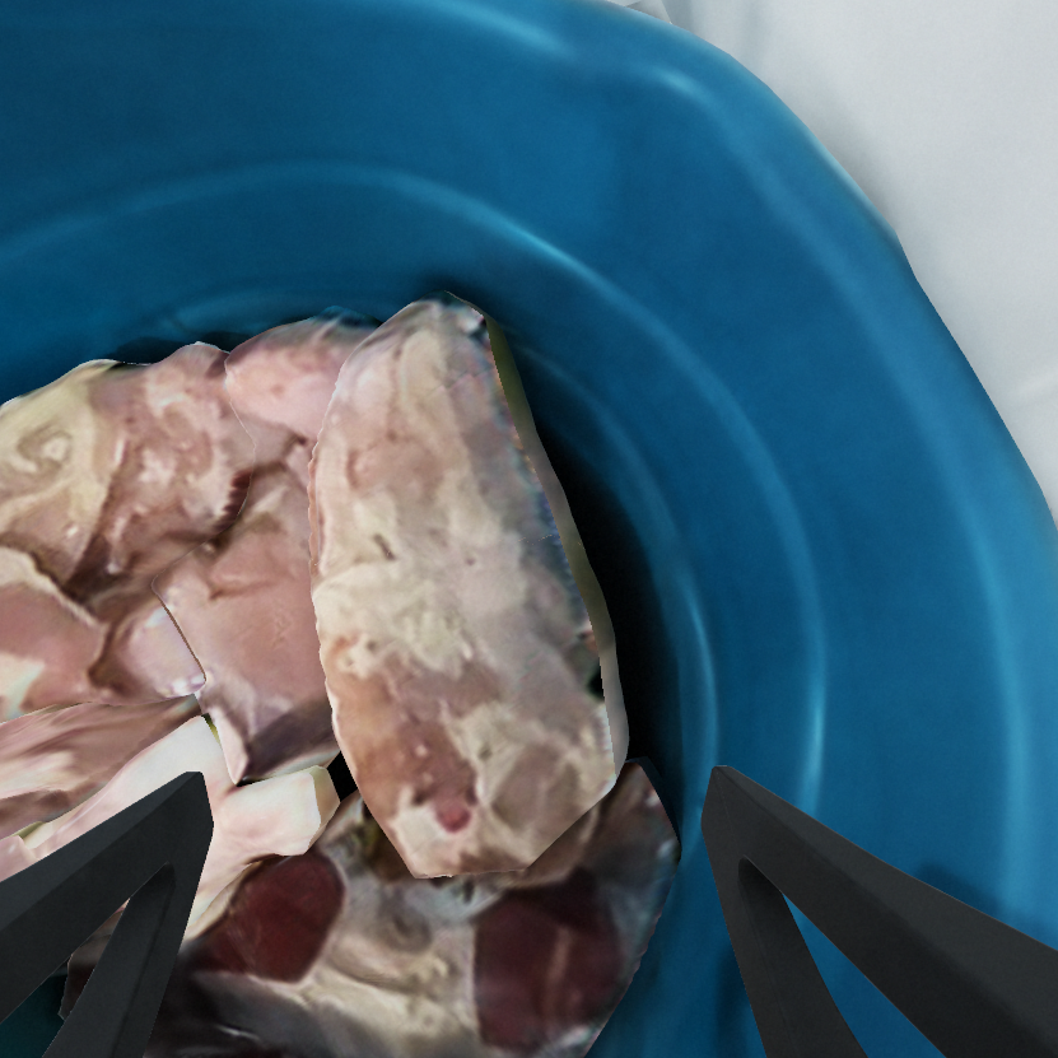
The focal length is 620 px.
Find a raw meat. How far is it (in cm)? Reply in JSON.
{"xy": [511, 667], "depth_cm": 20.9}
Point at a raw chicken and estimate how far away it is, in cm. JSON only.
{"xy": [120, 453], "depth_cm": 22.9}
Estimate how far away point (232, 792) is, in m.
0.214
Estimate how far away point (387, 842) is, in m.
0.218
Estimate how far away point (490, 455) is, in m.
0.223
